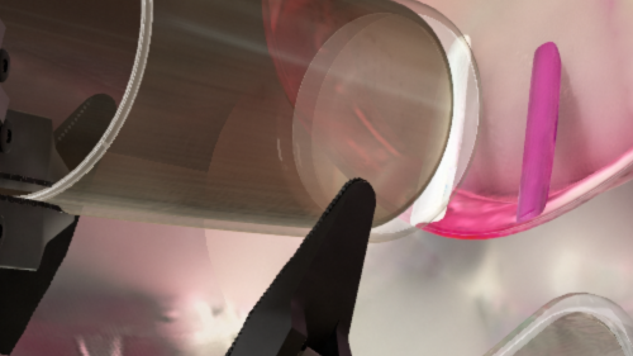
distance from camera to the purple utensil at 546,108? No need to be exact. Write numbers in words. eighty-four centimetres
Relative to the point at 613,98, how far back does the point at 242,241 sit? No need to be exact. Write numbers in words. eighteen centimetres
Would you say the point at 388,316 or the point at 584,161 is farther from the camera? the point at 388,316
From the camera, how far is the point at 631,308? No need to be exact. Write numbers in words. eighty-nine centimetres
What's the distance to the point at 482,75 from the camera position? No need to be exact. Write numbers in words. eighty-seven centimetres
